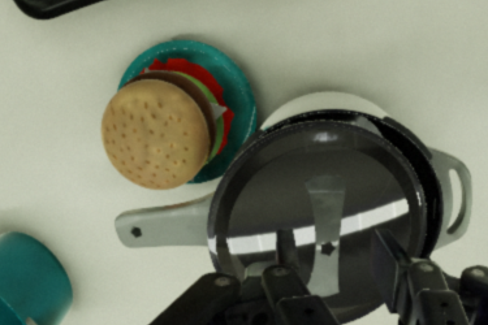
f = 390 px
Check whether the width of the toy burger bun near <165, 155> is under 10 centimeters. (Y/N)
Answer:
Y
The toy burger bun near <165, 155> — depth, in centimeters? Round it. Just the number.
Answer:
20
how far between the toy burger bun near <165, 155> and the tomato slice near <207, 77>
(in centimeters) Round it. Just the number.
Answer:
6
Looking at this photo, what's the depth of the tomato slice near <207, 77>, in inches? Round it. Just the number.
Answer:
9
